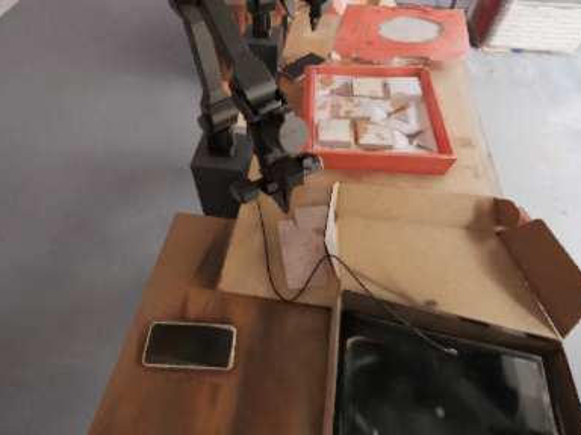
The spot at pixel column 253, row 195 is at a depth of 0.631m.
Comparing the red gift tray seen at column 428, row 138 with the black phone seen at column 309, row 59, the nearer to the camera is the red gift tray.
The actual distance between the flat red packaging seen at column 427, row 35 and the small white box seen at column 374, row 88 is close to 0.427m.
